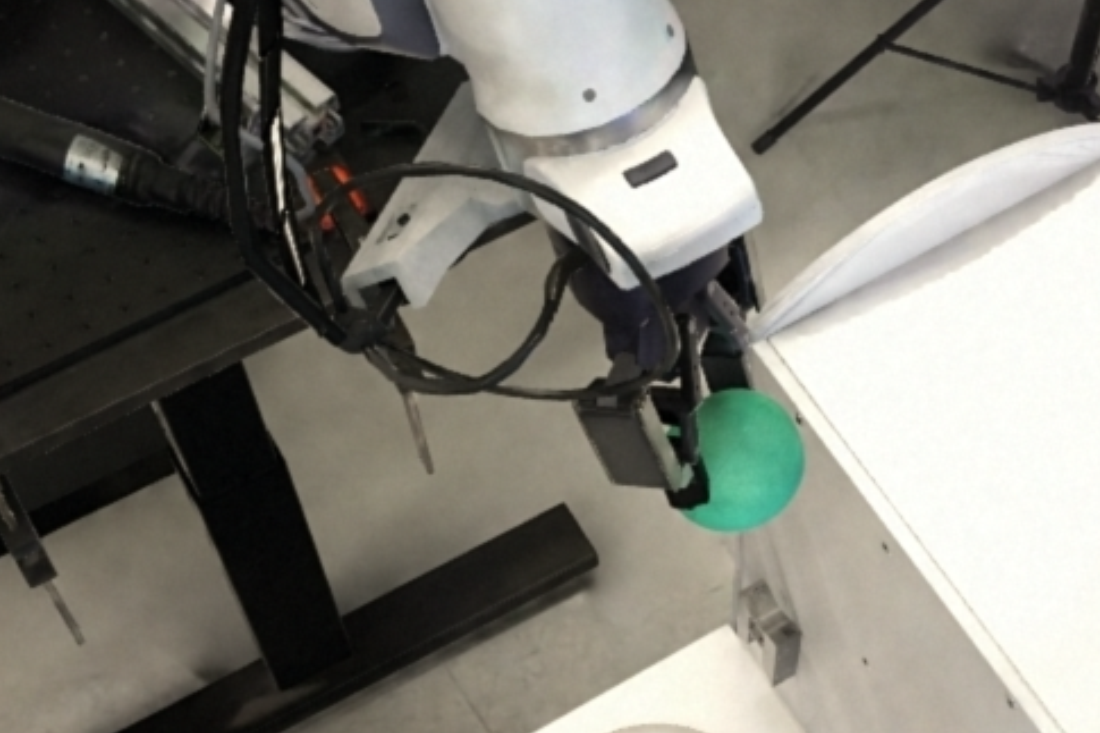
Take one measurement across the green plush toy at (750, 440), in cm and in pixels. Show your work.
Physical size ≈ 6.8 cm
Edges: (734, 532), (759, 390)
Apparent size = sqrt((759 - 734)^2 + (532 - 390)^2) = 144 px
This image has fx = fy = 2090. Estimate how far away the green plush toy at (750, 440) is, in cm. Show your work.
Depth = focal length * physical size / apparent size = 2090 * 6.8 / 144 = 98.7 cm
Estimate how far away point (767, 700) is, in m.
1.45
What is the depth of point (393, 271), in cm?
84.6
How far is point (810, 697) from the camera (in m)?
1.38
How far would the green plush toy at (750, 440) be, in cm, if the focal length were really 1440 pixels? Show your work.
Depth = focal length * physical size / apparent size = 1440 * 6.8 / 144 = 68.0 cm
